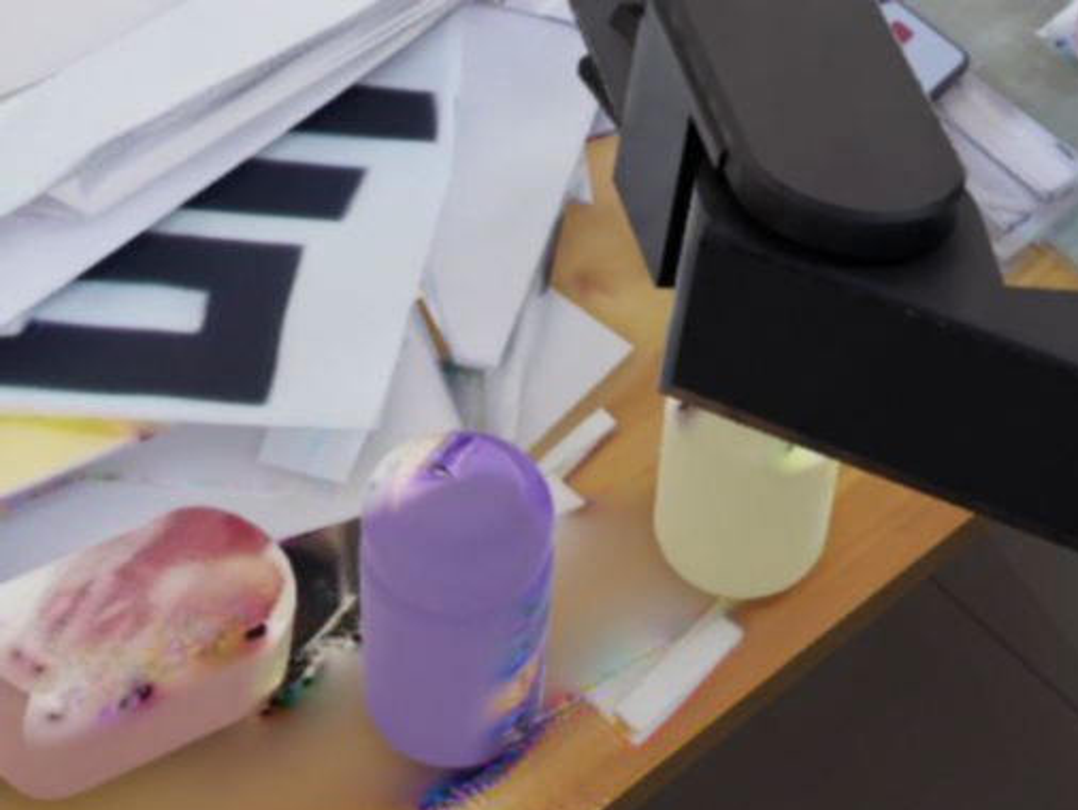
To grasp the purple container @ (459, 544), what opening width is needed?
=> 0.08 metres
